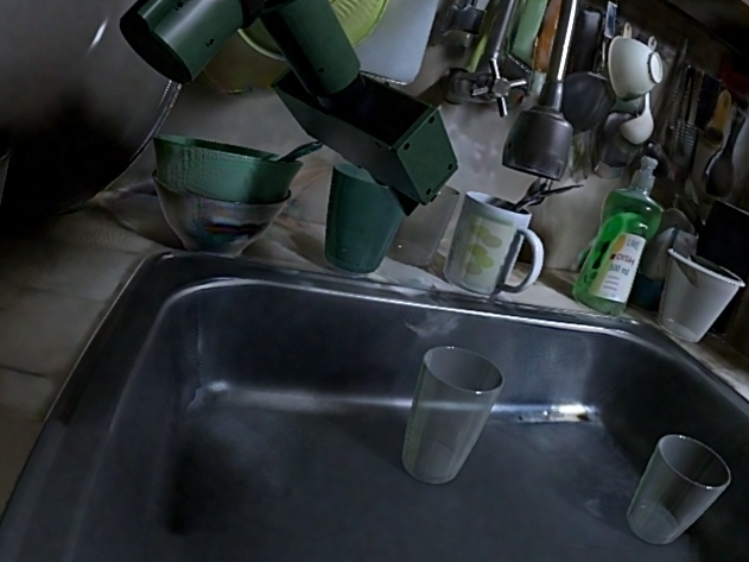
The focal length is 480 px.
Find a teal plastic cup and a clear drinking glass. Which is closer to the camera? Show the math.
Teal plastic cup: pixel (378, 221), depth: about 45.6 cm
Clear drinking glass: pixel (468, 401), depth: about 36.3 cm
Comparison: 36.3 < 45.6
Closer: clear drinking glass
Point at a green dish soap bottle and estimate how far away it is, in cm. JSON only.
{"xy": [605, 295], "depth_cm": 60.7}
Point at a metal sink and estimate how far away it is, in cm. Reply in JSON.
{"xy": [190, 456], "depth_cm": 33.5}
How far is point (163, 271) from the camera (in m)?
0.367
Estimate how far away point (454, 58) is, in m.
0.589
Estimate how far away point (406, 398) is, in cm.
49.8
